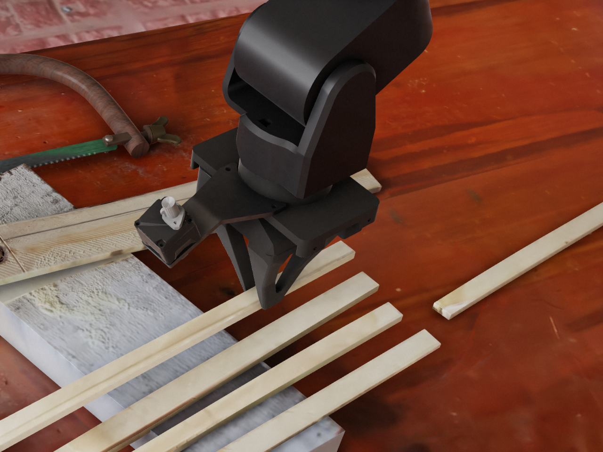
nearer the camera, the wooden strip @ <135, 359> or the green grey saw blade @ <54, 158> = wooden strip
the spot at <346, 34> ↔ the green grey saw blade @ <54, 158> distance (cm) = 33.1
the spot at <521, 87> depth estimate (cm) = 121.6
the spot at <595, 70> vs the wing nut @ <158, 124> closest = wing nut @ <158, 124>
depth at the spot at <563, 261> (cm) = 107.4
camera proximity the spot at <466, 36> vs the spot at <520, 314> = spot at <520, 314>
